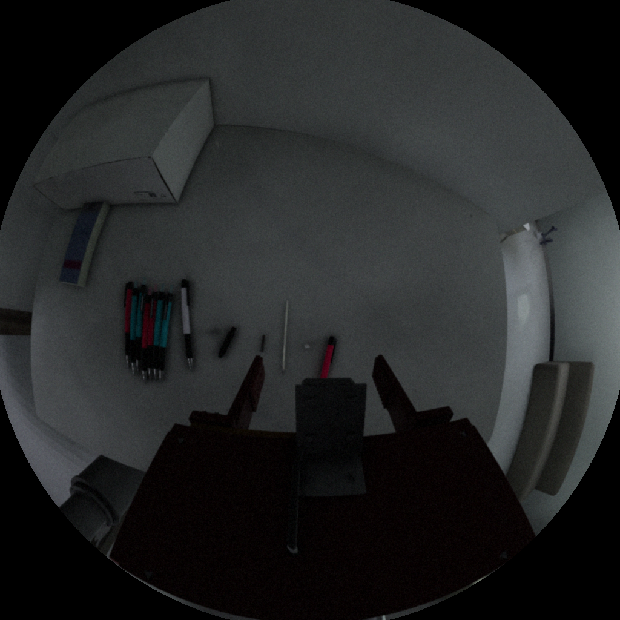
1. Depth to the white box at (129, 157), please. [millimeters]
166 mm
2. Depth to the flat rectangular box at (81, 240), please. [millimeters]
225 mm
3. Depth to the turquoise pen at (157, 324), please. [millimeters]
266 mm
